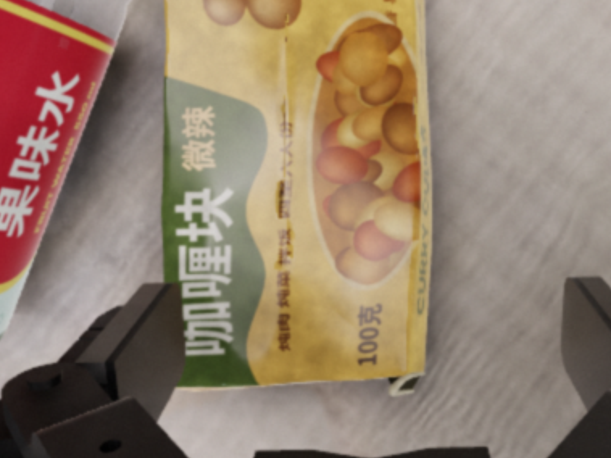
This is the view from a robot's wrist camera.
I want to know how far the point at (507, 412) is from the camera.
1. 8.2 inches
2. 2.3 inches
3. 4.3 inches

1

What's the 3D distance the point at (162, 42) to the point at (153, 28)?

0.2 inches.

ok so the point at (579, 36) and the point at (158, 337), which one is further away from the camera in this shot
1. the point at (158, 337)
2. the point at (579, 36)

2

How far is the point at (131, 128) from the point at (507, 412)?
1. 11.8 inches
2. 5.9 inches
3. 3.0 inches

2

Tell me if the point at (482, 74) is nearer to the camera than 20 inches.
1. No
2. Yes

2

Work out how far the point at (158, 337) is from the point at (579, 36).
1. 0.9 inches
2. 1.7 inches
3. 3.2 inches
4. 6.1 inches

4

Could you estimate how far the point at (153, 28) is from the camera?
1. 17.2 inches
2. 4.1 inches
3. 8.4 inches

3

